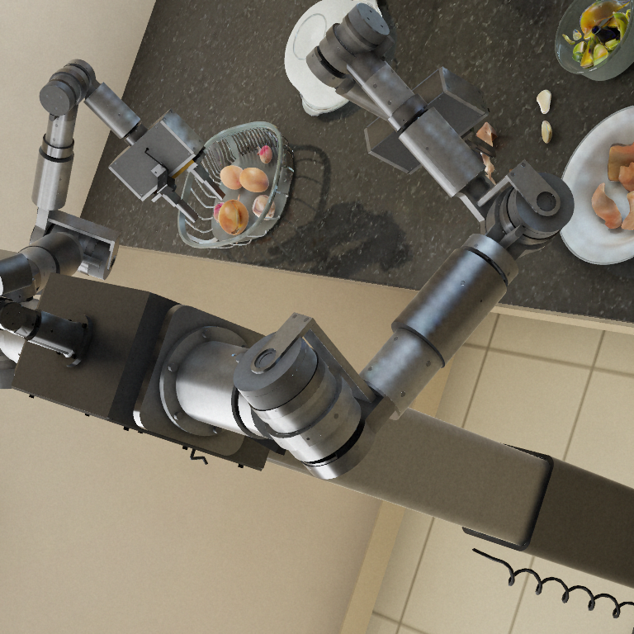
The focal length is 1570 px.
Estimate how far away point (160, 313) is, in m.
1.98
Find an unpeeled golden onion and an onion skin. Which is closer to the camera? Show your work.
Unpeeled golden onion: at (234, 210), depth ≈ 269.9 cm
Onion skin: at (612, 220), depth ≈ 206.8 cm
Comparison: 206.8 < 269.9
Closer to the camera: onion skin
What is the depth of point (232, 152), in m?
2.82
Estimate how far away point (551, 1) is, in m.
2.32
